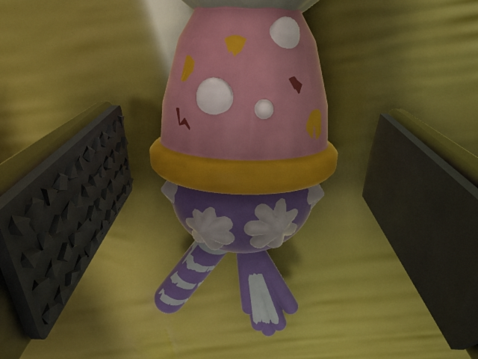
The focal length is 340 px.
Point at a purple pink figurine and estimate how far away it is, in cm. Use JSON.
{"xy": [235, 126], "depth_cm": 6.9}
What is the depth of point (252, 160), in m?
0.071
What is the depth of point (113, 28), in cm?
9.3
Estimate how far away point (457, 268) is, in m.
0.054
